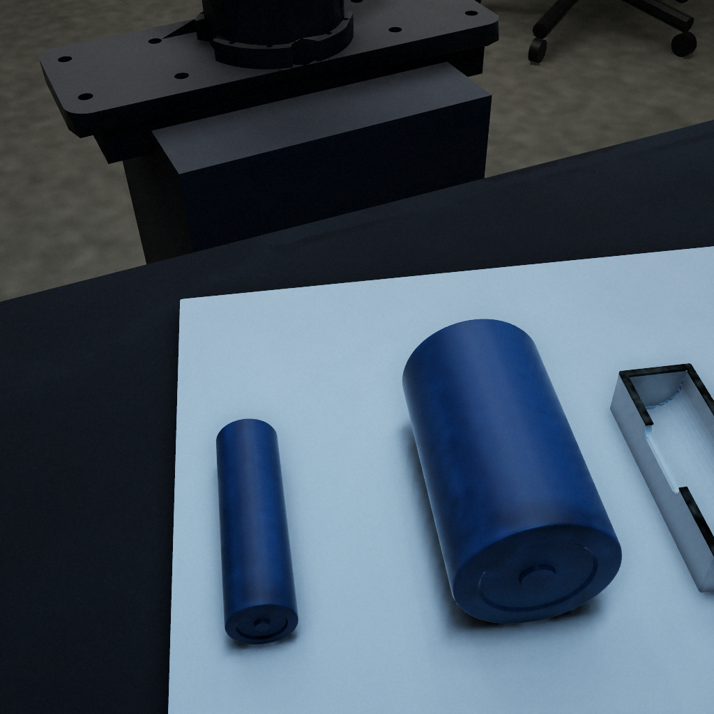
The blue rod near (270, 591) — depth, in centimetres? Reply in plain English.
16.5 cm from the camera.
How much jaw opening does the large blue cylinder near (499, 409) require, in centimetres? Reply in plain English.
roughly 3.2 cm
I'd like to know the width of the blue rod near (270, 591). Report lengths in centimetres. Reply in plain English.
Roughly 1.4 cm.
Tell me the actual length of the blue rod near (270, 591). Report lengths in centimetres. Reply in plain English.
Roughly 5.1 cm.
Tell me how long the large blue cylinder near (499, 409) is, end to end. Report lengths in centimetres. Reply in plain English.
Maybe 6.5 cm.
Where along the depth axis is the large blue cylinder near (499, 409), counting from the camera, in centimetres? Reply in plain English.
I'd estimate 17.3 cm.
